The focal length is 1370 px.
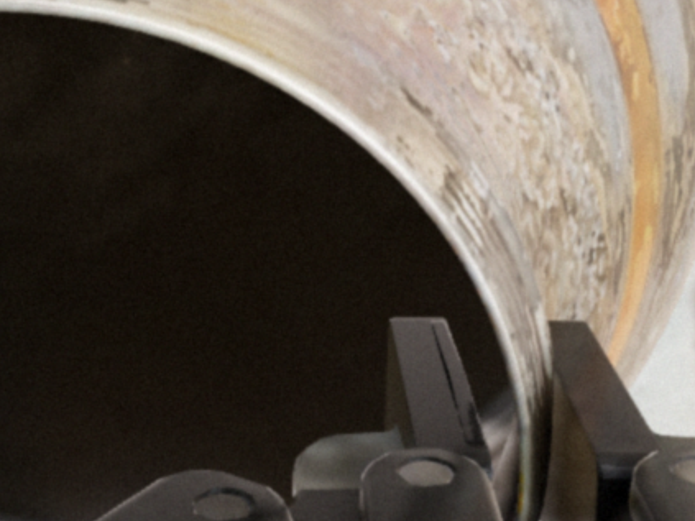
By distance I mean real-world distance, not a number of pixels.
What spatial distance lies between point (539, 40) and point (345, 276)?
15.3cm

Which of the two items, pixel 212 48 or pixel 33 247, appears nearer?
pixel 212 48

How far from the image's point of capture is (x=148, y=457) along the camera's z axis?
13.55 inches

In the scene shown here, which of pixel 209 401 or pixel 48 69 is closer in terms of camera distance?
pixel 48 69

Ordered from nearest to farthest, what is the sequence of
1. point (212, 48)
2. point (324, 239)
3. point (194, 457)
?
point (212, 48) → point (324, 239) → point (194, 457)

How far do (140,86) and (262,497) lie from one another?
0.20 metres

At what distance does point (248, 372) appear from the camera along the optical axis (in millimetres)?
337

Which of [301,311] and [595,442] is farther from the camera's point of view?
[301,311]

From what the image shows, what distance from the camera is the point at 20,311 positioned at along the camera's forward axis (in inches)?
12.80

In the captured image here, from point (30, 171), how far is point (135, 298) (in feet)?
0.13

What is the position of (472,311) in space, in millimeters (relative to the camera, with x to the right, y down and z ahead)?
(30, 12, 335)

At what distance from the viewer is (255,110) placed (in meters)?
0.31

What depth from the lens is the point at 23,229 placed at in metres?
0.32

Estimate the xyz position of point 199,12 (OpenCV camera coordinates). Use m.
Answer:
(-0.014, -0.023, 0.127)

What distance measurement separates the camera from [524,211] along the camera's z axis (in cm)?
17.1

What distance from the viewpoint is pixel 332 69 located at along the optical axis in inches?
5.20

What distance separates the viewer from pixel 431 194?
13.3cm

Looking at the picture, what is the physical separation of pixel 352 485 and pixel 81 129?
0.19 meters

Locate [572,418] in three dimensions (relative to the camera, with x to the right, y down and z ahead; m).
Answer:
(0.023, 0.016, 0.145)

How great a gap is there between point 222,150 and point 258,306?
0.04 metres

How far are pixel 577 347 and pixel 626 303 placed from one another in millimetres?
61

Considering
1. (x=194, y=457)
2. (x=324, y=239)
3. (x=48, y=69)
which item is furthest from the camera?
(x=194, y=457)

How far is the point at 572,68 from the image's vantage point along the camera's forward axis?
0.613ft
